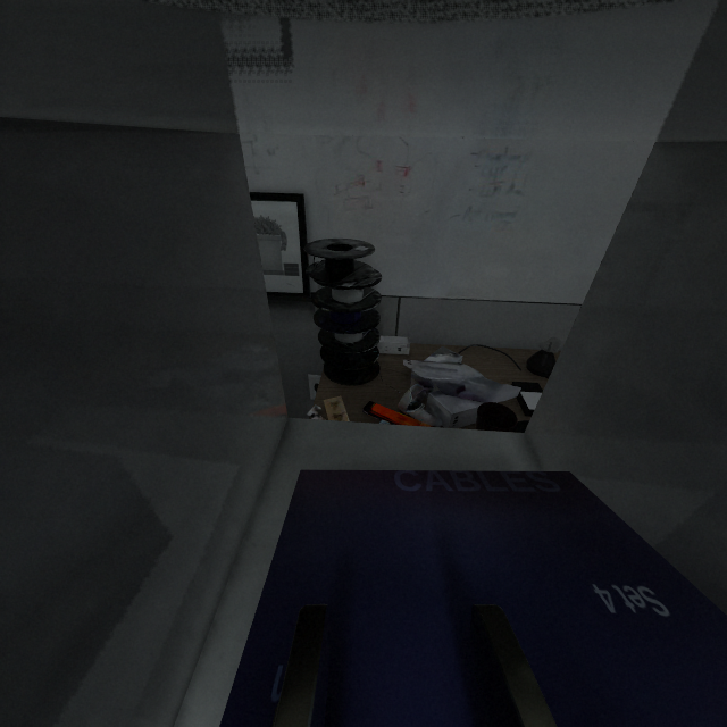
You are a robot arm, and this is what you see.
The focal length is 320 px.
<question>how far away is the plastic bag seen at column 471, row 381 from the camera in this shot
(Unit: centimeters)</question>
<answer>93.1 centimeters</answer>
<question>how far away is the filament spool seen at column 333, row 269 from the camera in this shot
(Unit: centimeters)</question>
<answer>89.1 centimeters</answer>
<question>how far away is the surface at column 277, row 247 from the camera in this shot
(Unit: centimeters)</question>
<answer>105.7 centimeters</answer>
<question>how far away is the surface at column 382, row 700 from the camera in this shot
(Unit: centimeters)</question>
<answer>9.3 centimeters</answer>
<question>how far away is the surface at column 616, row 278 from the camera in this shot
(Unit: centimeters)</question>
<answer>24.2 centimeters</answer>
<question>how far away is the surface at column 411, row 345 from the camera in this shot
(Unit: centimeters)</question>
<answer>124.6 centimeters</answer>
